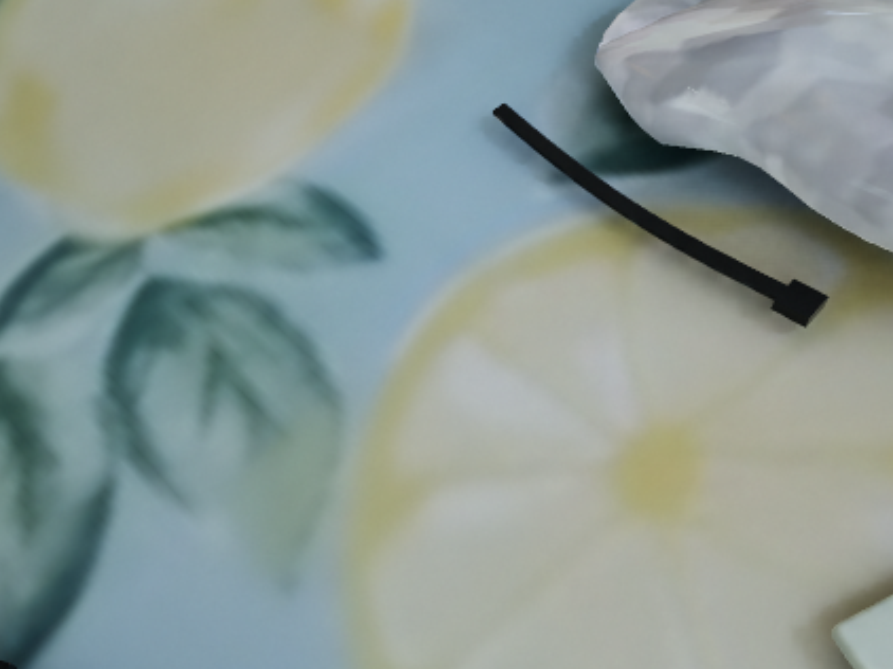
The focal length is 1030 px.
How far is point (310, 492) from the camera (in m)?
0.111
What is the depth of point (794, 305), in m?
0.114
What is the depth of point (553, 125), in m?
0.139
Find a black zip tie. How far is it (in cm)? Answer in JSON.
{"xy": [805, 301], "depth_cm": 11.4}
